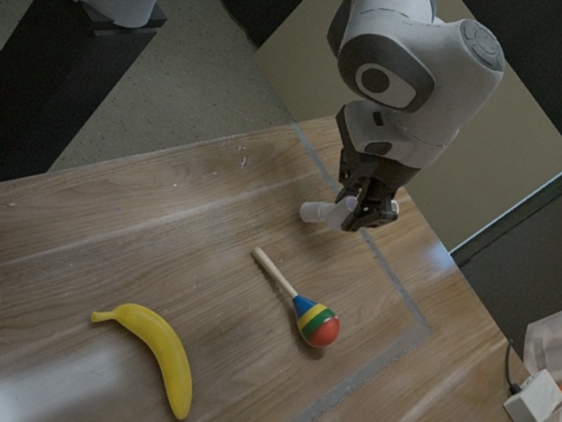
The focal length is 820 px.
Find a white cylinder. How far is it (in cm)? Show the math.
Position in the image: (335, 222)
Edge pixels: (330, 227), (350, 195)
Size in pixels = sqrt((350 - 330)**2 + (227 - 195)**2) = 38 px
Physical size ~ 5.3 cm
Depth = focal length * physical size / size in pixels = 820 * 5.3 / 38 = 114.4 cm
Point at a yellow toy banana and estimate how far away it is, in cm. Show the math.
Position in the image: (179, 384)
Edge pixels: (116, 307), (191, 392)
Size in pixels = sqrt((191 - 116)**2 + (392 - 307)**2) = 113 px
Physical size ~ 14.4 cm
Depth = focal length * physical size / size in pixels = 820 * 14.4 / 113 = 104.5 cm
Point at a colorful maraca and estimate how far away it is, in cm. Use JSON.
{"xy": [310, 314], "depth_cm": 125.2}
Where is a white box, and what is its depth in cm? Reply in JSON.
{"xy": [526, 404], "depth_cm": 150.4}
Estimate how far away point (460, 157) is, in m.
2.889
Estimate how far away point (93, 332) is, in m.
1.032
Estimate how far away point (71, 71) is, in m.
1.406
